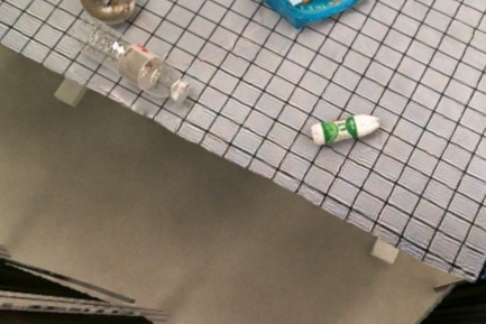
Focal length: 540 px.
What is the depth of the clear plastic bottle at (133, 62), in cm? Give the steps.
Actual span: about 21.5 cm
Edges: (75, 26), (179, 90)
Span in pixels = sqrt((179 - 75)^2 + (90 - 26)^2) = 122 px
Depth = focal length * actual span / span in pixels = 540 * 21.5 / 122 = 95.2 cm
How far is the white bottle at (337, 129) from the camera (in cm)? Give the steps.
Actual span: about 11.8 cm
Edges: (312, 135), (379, 121)
Span in pixels = sqrt((379 - 312)^2 + (135 - 121)^2) = 68 px
Depth = focal length * actual span / span in pixels = 540 * 11.8 / 68 = 93.7 cm
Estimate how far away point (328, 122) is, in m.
0.924
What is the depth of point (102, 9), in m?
0.947
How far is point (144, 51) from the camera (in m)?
0.932
